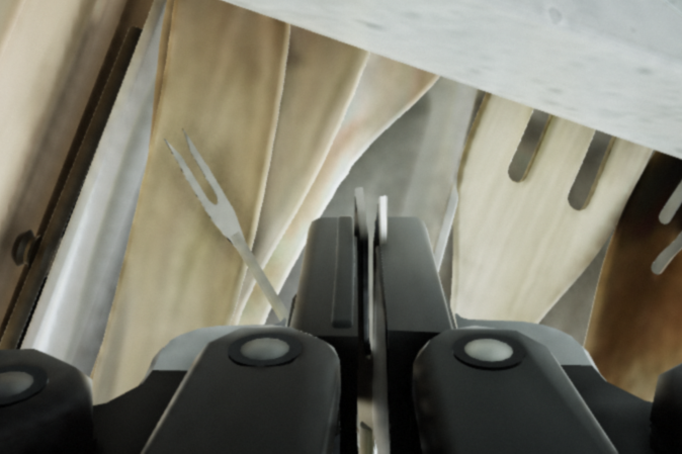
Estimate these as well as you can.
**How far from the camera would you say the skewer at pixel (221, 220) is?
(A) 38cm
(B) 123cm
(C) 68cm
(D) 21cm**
(D)

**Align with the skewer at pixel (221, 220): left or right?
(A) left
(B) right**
(A)

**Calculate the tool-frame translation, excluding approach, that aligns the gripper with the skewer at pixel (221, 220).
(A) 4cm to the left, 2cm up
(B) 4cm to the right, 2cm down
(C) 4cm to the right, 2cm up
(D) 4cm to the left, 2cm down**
(D)

